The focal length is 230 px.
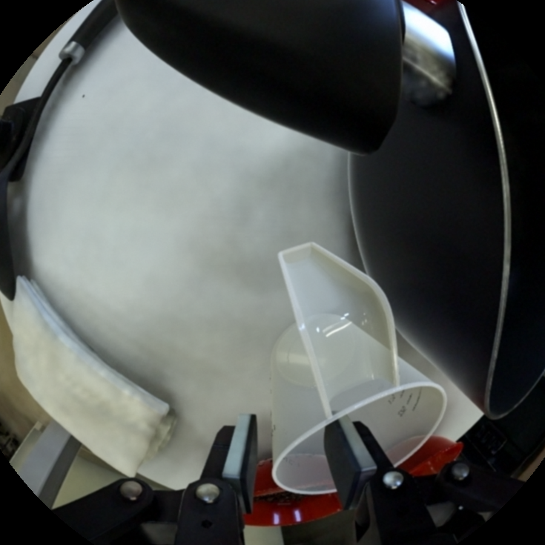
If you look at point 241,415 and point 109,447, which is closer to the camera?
point 241,415

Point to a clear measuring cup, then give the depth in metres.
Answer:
[308,388], 0.076 metres

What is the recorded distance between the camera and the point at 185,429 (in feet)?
0.52

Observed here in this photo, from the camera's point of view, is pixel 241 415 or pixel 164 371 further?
pixel 164 371

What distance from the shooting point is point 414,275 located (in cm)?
6.4

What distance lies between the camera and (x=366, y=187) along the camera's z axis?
80 mm

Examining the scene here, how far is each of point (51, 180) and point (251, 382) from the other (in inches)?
8.36

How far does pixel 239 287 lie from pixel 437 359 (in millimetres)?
110

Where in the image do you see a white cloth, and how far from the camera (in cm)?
(92, 418), 11.6 cm

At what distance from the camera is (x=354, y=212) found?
9.9cm

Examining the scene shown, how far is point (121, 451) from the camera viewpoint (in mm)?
123

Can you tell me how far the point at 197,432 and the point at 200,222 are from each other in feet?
0.58

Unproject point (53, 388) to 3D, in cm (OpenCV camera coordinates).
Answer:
(-19.2, 10.2, 11.1)

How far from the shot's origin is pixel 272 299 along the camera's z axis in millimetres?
136

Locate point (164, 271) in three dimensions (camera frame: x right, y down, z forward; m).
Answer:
(-0.064, -0.001, 0.124)

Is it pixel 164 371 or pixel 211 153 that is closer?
pixel 211 153

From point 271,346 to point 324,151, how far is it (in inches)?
5.02

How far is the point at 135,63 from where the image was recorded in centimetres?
8.6

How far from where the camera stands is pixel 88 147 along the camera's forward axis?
3.85 inches
